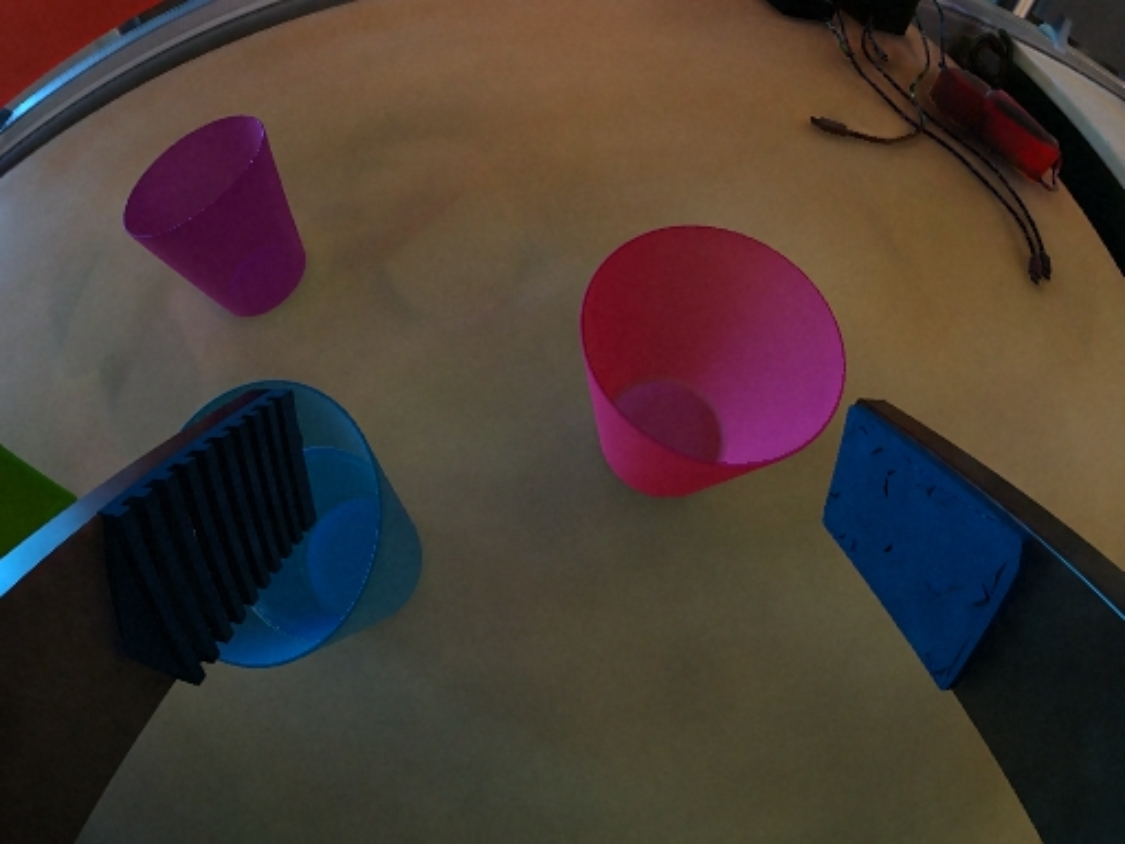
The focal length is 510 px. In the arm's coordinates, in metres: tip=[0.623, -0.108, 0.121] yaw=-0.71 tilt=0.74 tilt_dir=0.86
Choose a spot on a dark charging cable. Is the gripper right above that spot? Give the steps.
Dark charging cable: pixel (833, 124)
Spot straight below the gripper: (561, 555)
Gap right in the image ≈ 0.190 m
Gap up in the image ≈ 0.284 m
Image right, in the arm's axes = (cos(yaw), sin(yaw)) = (cos(-0.71), sin(-0.71)) = (0.758, -0.652)
Image up, in the arm's axes = (-sin(yaw), cos(yaw)) = (0.652, 0.758)
Move = gap right × image right + gap up × image up = 0.190 × (0.758, -0.652) + 0.284 × (0.652, 0.758) = (0.329, 0.091) m
Target = tip + move = (0.623, -0.108) + (0.329, 0.091) = (0.952, -0.017) m
Distance to move = √(0.329² + 0.091²) = 0.341 m
Lined up (within 0.02 m)? 0.341 ≥ 0.02, so no
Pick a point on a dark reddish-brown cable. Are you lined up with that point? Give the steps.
Dark reddish-brown cable: pixel (1036, 262)
Spot straight below the gripper: (561, 555)
Gap right in the image ≈ 0.349 m
Gap up in the image ≈ 0.186 m
Image right, in the arm's axes = (cos(yaw), sin(yaw)) = (cos(-0.71), sin(-0.71)) = (0.758, -0.652)
Image up, in the arm's axes = (-sin(yaw), cos(yaw)) = (0.652, 0.758)
Move = gap right × image right + gap up × image up = 0.349 × (0.758, -0.652) + 0.186 × (0.652, 0.758) = (0.386, -0.087) m
Target = tip + move = (0.623, -0.108) + (0.386, -0.087) = (1.009, -0.195) m
Distance to move = √(0.386² + (-0.087)²) = 0.396 m
Lined up (within 0.02 m)? 0.396 ≥ 0.02, so no
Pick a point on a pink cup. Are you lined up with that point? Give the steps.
Pink cup: pixel (723, 398)
Spot straight below the gripper: (561, 555)
Gap right in the image ≈ 0.066 m
Gap up in the image ≈ 0.063 m
Image right, in the arm's axes = (cos(yaw), sin(yaw)) = (cos(-0.71), sin(-0.71)) = (0.758, -0.652)
Image up, in the arm's axes = (-sin(yaw), cos(yaw)) = (0.652, 0.758)
Move = gap right × image right + gap up × image up = 0.066 × (0.758, -0.652) + 0.063 × (0.652, 0.758) = (0.091, 0.005) m
Target = tip + move = (0.623, -0.108) + (0.091, 0.005) = (0.714, -0.103) m
Distance to move = √(0.091² + 0.005²) = 0.091 m
Lined up (within 0.02 m)? 0.091 ≥ 0.02, so no
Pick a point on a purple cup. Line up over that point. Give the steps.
Purple cup: pixel (187, 194)
Spot straight below the gripper: (561, 555)
Gap right in the image ≈ -0.193 m
Gap up in the image ≈ 0.154 m
Image right, in the arm's axes = (cos(yaw), sin(yaw)) = (cos(-0.71), sin(-0.71)) = (0.758, -0.652)
Image up, in the arm's axes = (-sin(yaw), cos(yaw)) = (0.652, 0.758)
Move = gap right × image right + gap up × image up = -0.193 × (0.758, -0.652) + 0.154 × (0.652, 0.758) = (-0.046, 0.243) m
Target = tip + move = (0.623, -0.108) + (-0.046, 0.243) = (0.577, 0.135) m
Distance to move = √((-0.046)² + 0.243²) = 0.247 m
Already lined up (within 0.02 m)? 0.247 ≥ 0.02, so no
